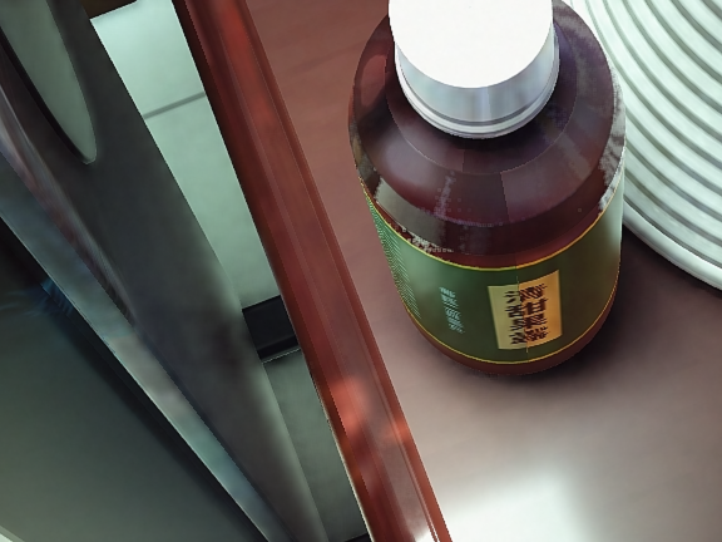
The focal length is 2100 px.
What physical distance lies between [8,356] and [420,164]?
0.220m

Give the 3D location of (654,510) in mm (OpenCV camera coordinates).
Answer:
(73, 59, 518)

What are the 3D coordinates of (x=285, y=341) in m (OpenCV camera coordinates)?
(-0.047, 0.044, 1.313)

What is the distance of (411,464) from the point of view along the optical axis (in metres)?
0.528

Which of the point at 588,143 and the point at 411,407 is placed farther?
the point at 411,407

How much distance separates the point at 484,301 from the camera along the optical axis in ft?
1.498

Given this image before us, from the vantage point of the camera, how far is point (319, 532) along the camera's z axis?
120.9cm

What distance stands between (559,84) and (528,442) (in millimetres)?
146

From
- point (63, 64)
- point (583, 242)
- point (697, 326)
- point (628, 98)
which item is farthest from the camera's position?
point (63, 64)

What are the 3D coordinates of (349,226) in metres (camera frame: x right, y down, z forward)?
(-0.003, -0.012, 0.545)

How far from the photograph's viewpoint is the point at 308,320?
21.35 inches

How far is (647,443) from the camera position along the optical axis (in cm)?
52.2

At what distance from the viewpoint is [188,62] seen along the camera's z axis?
139.7cm

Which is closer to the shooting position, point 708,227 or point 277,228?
point 708,227

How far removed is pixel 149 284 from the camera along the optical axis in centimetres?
69.6

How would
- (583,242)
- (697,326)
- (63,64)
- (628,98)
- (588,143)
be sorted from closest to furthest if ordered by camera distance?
(588,143) < (583,242) < (628,98) < (697,326) < (63,64)

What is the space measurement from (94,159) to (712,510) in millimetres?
234

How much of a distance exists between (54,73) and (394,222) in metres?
0.221

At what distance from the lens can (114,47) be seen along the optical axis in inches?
55.31

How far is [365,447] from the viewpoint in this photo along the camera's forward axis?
1.741 feet

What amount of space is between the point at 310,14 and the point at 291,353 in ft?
2.568

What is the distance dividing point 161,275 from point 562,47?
37.5 centimetres

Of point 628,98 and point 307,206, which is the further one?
point 307,206
